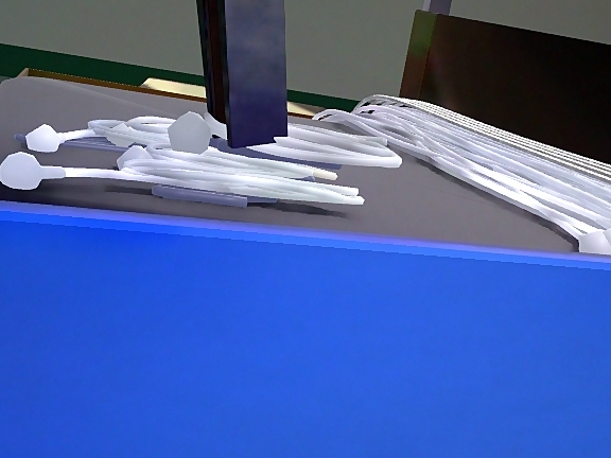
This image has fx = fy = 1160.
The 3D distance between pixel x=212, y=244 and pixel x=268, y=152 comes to 4 inches.
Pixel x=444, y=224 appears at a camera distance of 22 inches.
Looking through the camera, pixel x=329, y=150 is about 17 inches away.
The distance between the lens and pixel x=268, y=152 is 16 inches.
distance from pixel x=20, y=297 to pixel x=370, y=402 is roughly 4 inches
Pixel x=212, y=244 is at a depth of 13 inches.
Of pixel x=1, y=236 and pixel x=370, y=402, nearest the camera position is pixel x=1, y=236.
